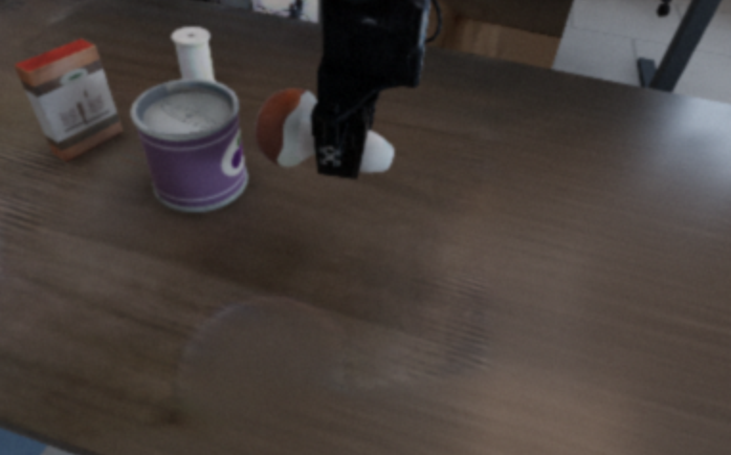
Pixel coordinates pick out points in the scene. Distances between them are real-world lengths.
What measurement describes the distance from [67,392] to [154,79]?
28.7 cm

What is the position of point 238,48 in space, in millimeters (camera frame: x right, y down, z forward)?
(-123, -173, 495)

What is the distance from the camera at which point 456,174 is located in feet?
1.261

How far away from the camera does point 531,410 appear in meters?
0.263

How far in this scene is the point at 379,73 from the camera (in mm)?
245

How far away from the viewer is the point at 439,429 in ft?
0.833

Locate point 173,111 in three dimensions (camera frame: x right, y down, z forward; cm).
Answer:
(-12.1, -7.3, 32.5)

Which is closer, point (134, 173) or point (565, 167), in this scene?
point (134, 173)

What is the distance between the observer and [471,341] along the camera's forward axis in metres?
0.288

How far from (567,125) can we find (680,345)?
0.210 meters

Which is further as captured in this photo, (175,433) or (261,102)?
(261,102)

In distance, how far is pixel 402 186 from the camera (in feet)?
1.221

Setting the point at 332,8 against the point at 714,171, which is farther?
the point at 714,171

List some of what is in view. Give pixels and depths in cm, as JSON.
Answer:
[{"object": "white spool", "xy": [194, 54], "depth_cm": 40.8}, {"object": "round can", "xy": [215, 173], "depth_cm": 32.6}]

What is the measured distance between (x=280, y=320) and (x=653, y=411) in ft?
0.649

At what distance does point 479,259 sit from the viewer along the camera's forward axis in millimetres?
329

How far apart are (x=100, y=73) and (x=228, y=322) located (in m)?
0.203

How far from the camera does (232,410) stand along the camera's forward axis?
25.4cm
